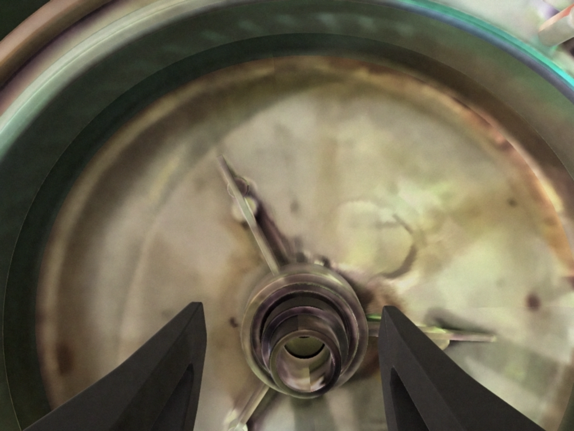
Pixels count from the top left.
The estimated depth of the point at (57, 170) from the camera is 0.12 m.
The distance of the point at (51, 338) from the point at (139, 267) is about 0.03 m.
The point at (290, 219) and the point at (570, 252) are 0.08 m apart.
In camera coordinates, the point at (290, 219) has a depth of 0.14 m.
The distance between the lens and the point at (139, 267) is 0.13 m.
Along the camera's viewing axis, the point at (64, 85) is 0.09 m out.
